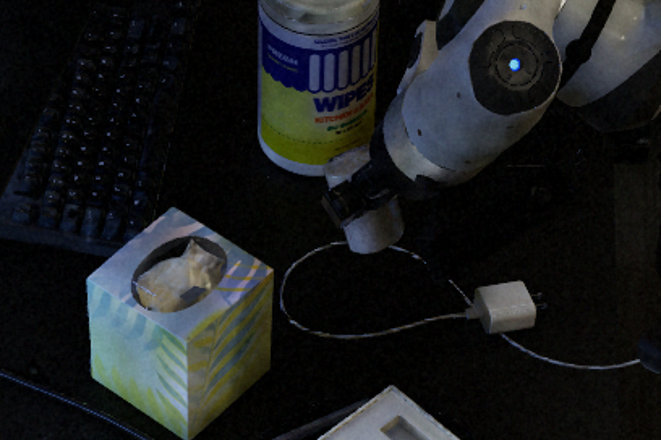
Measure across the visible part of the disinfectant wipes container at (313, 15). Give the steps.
True span ≈ 10.6 cm
Edge pixels: (258, 54), (377, 54)
Span in pixels = 377 - 258 = 119 px
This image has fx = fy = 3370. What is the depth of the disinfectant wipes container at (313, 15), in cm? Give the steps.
Distance from the camera = focal length × true span / span in pixels = 3370 × 10.6 / 119 = 300.2 cm
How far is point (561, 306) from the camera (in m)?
2.96
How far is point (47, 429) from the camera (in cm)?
287.9
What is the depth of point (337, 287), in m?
2.98
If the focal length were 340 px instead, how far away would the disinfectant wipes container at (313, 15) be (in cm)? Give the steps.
Distance from the camera = focal length × true span / span in pixels = 340 × 10.6 / 119 = 30.3 cm
